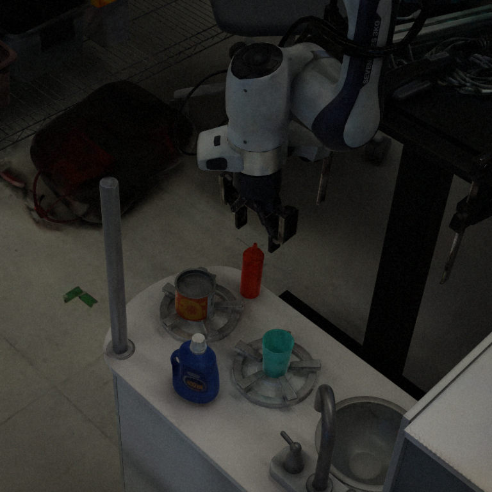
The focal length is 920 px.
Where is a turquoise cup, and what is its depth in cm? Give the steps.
Location: (275, 350)
Edges: (262, 353), (291, 353)
Span in pixels = 291 - 262 = 29 px
True span ≈ 4.4 cm
Depth = focal length * true span / span in pixels = 920 * 4.4 / 29 = 139.6 cm
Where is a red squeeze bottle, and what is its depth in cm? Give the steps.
Location: (248, 272)
Edges: (240, 278), (261, 280)
Span in pixels = sqrt((261 - 240)^2 + (280 - 278)^2) = 21 px
True span ≈ 3.4 cm
Depth = focal length * true span / span in pixels = 920 * 3.4 / 21 = 149.0 cm
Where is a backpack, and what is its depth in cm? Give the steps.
Location: (123, 116)
Edges: (34, 203), (172, 106)
Span in pixels = sqrt((172 - 34)^2 + (203 - 106)^2) = 169 px
True span ≈ 42.9 cm
Depth = focal length * true span / span in pixels = 920 * 42.9 / 169 = 233.5 cm
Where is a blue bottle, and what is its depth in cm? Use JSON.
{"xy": [188, 375], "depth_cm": 135.4}
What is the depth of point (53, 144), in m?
2.28
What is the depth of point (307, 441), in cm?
135.5
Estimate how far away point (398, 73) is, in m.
1.43
